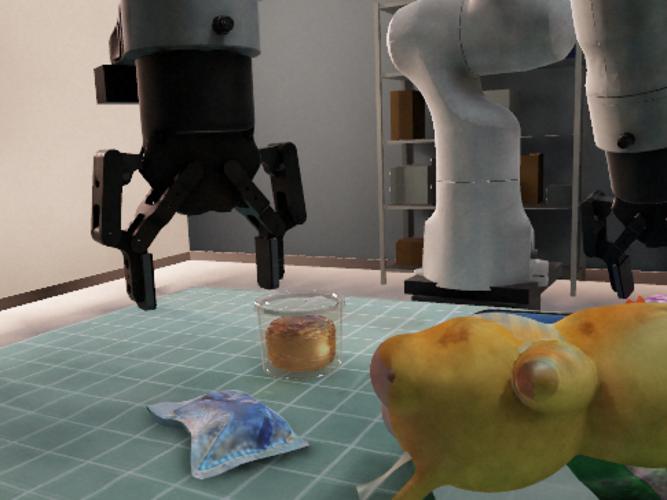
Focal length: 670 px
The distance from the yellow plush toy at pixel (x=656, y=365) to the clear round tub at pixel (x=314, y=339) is 12 inches.
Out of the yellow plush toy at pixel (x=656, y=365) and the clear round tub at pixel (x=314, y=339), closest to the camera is the yellow plush toy.
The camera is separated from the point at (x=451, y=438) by 13 inches.
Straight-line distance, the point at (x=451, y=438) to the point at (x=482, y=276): 22 inches.
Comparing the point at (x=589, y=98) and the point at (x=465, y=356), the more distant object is the point at (x=589, y=98).
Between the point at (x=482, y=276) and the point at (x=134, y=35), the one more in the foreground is the point at (x=134, y=35).
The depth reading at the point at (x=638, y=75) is 20 inches.
